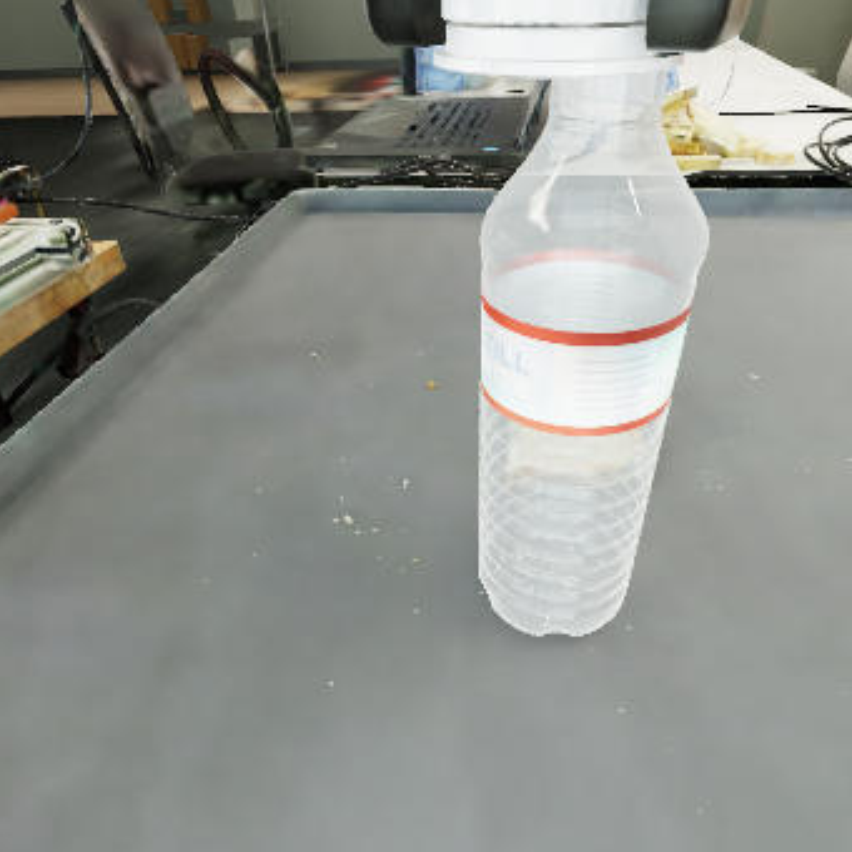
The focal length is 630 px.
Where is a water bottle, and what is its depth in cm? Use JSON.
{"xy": [592, 309], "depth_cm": 15.7}
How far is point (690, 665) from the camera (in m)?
0.237
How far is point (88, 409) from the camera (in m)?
0.385
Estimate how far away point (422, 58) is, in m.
1.169
